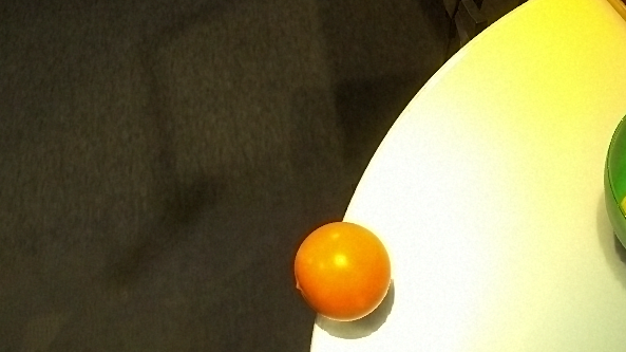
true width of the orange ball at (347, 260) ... 6.9 cm
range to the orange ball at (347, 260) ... 40.4 cm
